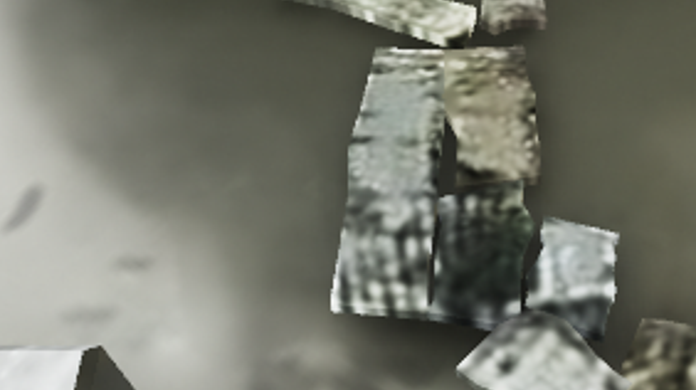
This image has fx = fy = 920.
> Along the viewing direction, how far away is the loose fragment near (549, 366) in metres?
0.164 meters or so.
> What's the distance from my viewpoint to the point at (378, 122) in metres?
I'd estimate 0.204 meters.
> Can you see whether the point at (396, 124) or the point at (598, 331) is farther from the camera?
Probably the point at (396, 124).
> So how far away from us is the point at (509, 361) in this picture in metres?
Roughly 0.167 meters.
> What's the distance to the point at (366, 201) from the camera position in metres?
0.192 meters, roughly.
